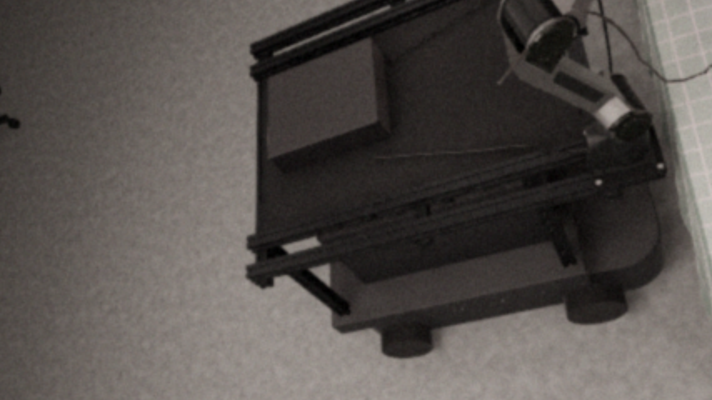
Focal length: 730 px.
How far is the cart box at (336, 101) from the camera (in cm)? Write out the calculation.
Real span ~ 27.0 cm
Edges: (268, 124), (386, 85)
Span in pixels = sqrt((386 - 268)**2 + (124 - 85)**2) = 124 px
Distance from the camera = focal length * real span / span in pixels = 730 * 27.0 / 124 = 159.0 cm
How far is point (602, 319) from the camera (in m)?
1.814
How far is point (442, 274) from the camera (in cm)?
183.5
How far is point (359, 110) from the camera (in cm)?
151.1
